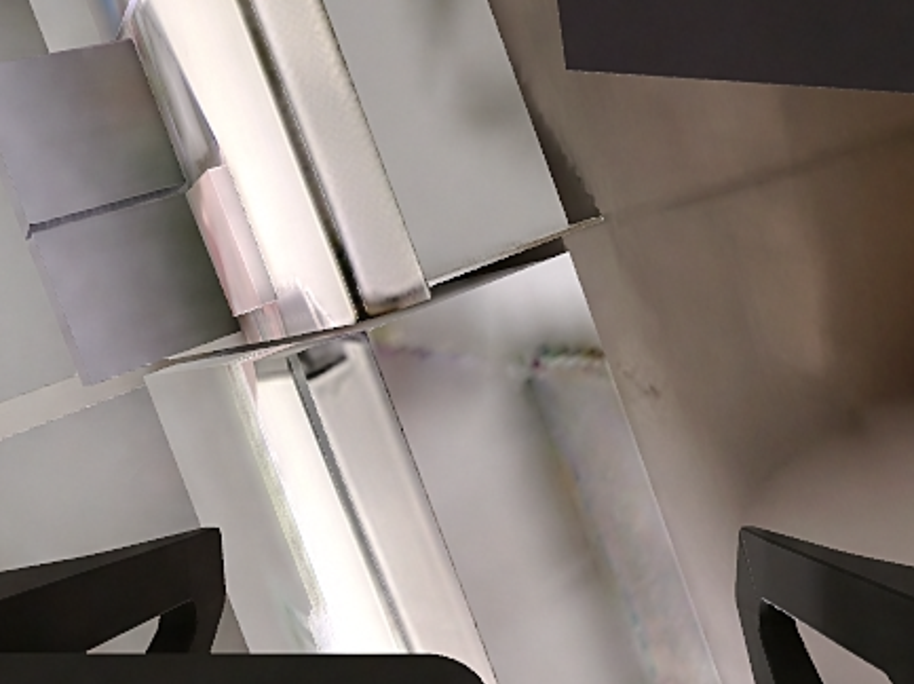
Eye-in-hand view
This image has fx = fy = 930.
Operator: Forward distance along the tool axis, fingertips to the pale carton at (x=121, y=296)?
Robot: Close to 37.9 cm.
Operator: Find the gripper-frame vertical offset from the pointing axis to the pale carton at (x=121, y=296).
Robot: The gripper's vertical error to the pale carton at (x=121, y=296), expressed in its own frame, is 4.7 cm down.
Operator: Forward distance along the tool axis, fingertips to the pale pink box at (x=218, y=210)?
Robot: Close to 34.0 cm.
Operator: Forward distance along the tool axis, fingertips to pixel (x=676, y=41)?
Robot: Close to 10.6 cm.
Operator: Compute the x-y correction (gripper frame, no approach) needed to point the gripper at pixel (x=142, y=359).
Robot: To line the gripper up with pixel (x=142, y=359) in its own frame, it should move 21.0 cm left and 8.4 cm down.
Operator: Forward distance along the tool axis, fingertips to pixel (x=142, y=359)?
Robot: Close to 37.2 cm.
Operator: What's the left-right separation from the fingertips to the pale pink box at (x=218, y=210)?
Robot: 14.9 cm left to line up with the pale pink box at (x=218, y=210).
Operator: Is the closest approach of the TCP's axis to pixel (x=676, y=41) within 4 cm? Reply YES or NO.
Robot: NO.
